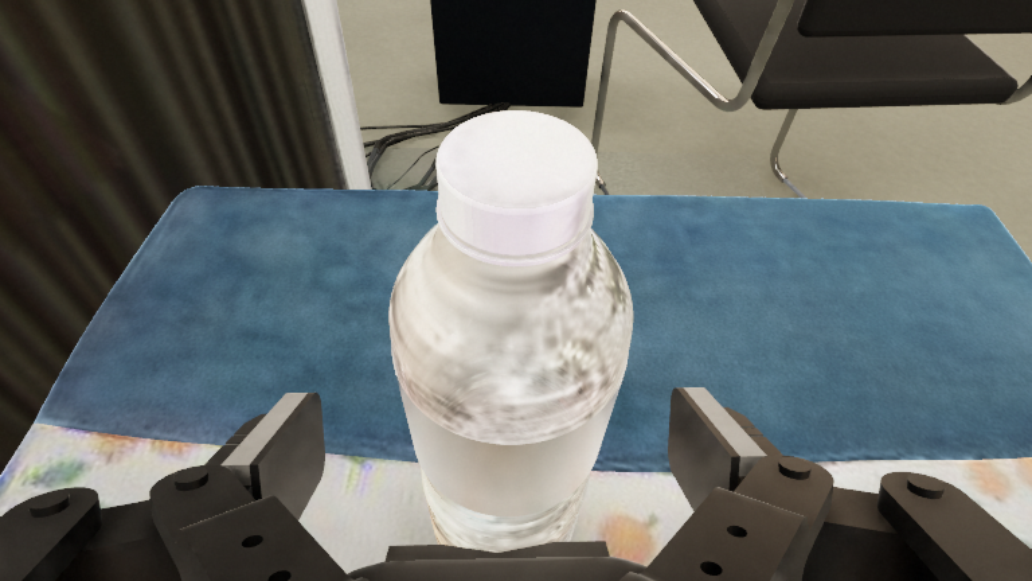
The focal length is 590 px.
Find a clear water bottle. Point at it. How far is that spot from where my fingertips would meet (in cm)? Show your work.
Where the fingertips would meet: at (497, 416), depth ≈ 15.0 cm
Clear water bottle: at (523, 365), depth ≈ 11.9 cm
Ahead = object depth − fingertip depth = 11.9 − 15.0 = -3.1 cm
Right of the fingertips ≈ 0.6 cm
Down from the fingertips ≈ -1.7 cm
Straight-line distance = √(ahead² + right² + down²) = √((-3.1)² + 0.6² + (-1.7)²) = 3.6 cm
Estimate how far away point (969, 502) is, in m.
0.091
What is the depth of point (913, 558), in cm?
9.1
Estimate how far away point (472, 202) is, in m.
0.101
